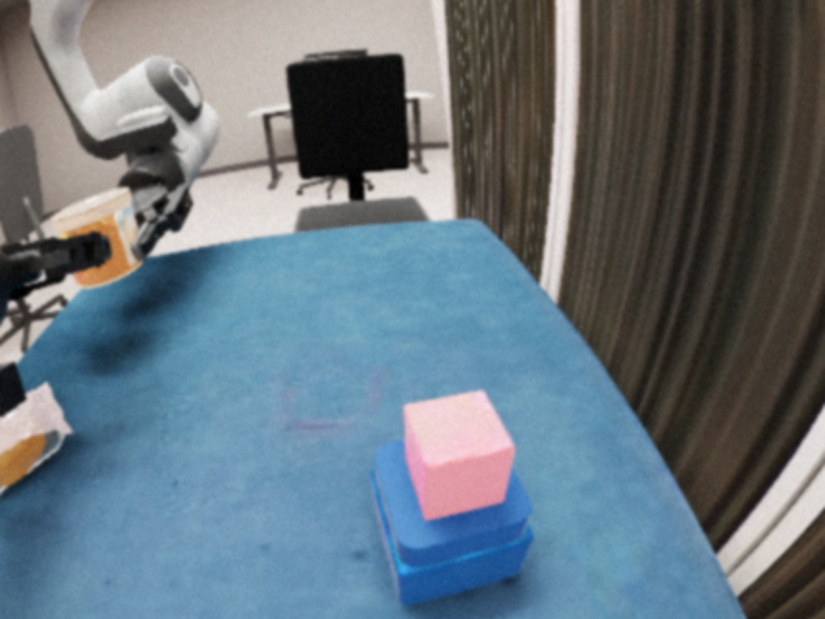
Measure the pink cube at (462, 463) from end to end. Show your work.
Real span ≈ 4.9 cm
Endpoints: (449, 397), (472, 510)
Span in the image = √((472 - 449)² + (510 - 397)²) = 115 px
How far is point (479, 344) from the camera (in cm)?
36.5
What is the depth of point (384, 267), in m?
0.497
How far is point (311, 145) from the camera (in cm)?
139.6
